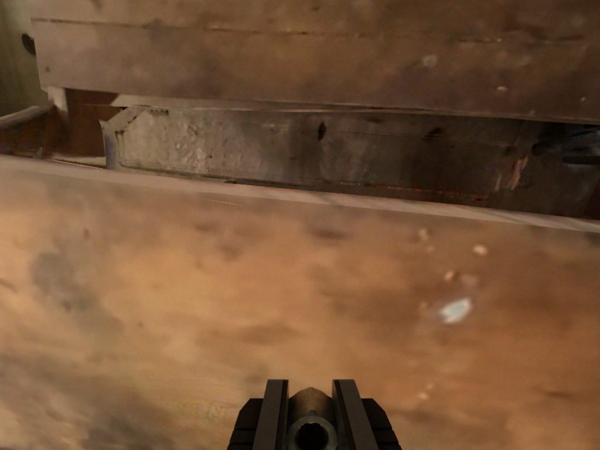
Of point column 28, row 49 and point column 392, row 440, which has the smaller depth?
point column 392, row 440
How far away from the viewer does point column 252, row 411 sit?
7.0cm
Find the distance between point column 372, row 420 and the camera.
6.7cm
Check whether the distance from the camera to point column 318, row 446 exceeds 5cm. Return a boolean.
true
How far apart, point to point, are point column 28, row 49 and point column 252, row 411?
128.0cm
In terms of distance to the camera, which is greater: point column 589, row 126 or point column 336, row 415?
point column 589, row 126
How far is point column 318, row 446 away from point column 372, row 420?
2.0cm
